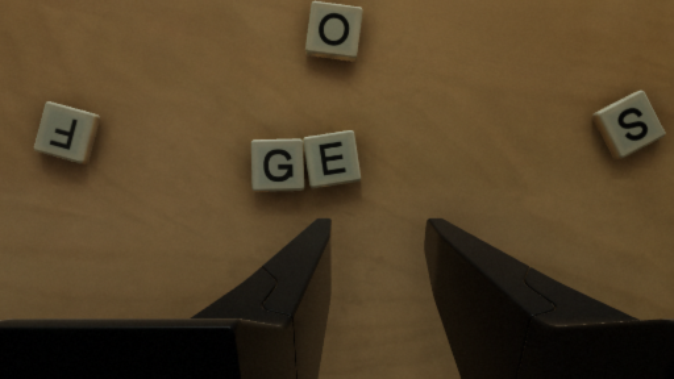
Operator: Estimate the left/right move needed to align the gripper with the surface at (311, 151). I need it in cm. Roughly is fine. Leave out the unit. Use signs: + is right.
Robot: -2
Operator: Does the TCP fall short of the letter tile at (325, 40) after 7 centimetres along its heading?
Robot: Nope
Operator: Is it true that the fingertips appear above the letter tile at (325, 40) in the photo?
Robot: Nope
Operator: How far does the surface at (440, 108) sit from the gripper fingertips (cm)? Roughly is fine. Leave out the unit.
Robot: 6
